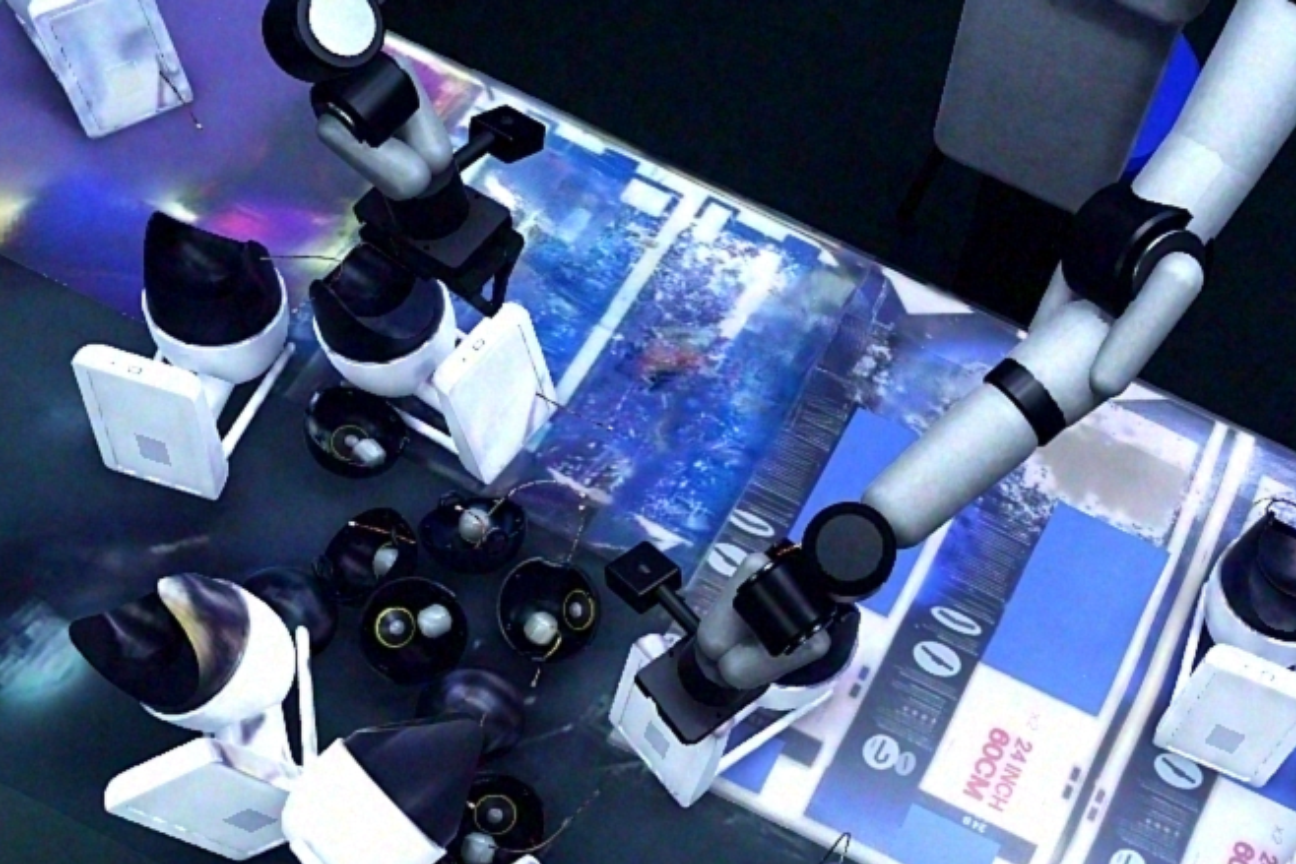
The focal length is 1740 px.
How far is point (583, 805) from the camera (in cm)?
138.7
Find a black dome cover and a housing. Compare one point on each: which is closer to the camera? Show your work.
Black dome cover: pixel (570, 599), depth ≈ 147.2 cm
Housing: pixel (213, 660), depth ≈ 129.3 cm
Depths: 129.3 < 147.2
Answer: housing
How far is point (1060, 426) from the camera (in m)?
1.193
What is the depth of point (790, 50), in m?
2.689
